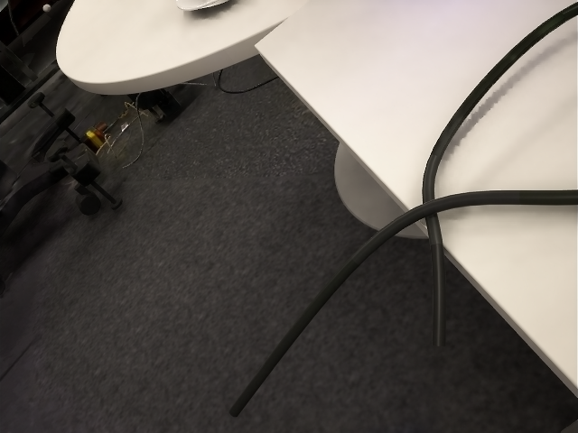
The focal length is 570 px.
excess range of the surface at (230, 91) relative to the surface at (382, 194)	31.8 inches.
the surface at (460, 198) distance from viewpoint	10.0 inches.
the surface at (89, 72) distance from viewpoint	33.0 inches.
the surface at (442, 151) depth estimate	11.0 inches.
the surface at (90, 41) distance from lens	37.0 inches.
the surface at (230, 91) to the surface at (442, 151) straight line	78.6 inches.
